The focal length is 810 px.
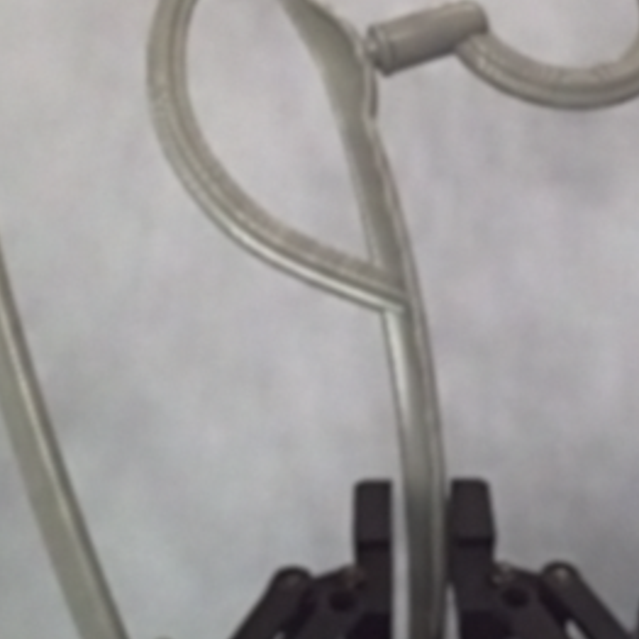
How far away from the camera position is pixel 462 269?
0.255m

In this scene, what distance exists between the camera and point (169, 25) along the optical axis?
190mm

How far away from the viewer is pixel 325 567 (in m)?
0.253

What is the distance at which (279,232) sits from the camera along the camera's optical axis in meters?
0.176

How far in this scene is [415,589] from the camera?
0.156m

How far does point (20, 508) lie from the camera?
1.031 feet

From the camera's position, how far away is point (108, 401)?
30.4 centimetres

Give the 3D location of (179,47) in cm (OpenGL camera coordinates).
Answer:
(-3.5, 6.7, -19.0)

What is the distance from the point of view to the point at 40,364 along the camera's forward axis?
32.4 cm

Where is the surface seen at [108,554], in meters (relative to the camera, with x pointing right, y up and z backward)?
(-0.081, -0.087, -0.290)

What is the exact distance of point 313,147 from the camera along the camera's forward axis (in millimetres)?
289

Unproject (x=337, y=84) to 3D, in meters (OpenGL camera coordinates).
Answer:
(0.003, 0.055, -0.184)

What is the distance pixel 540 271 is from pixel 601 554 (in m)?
0.088

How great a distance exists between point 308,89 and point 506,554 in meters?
0.181
